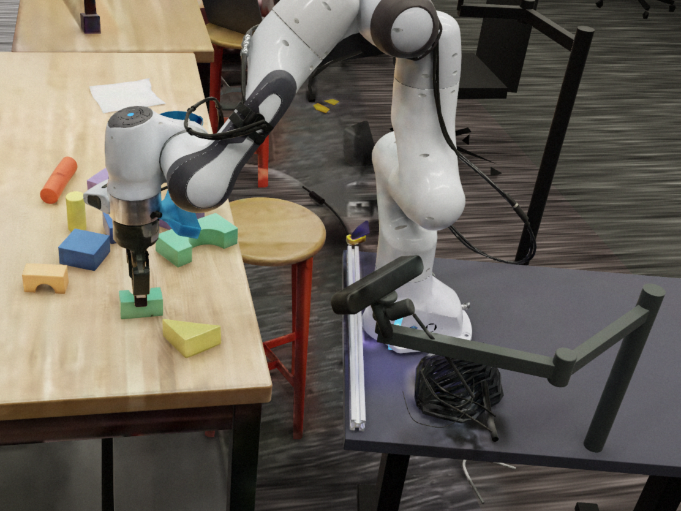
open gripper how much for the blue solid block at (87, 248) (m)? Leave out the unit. 0.1
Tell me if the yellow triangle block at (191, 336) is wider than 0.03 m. yep
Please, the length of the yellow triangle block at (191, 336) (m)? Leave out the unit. 0.1
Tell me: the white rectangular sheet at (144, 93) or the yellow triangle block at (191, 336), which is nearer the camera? yellow triangle block
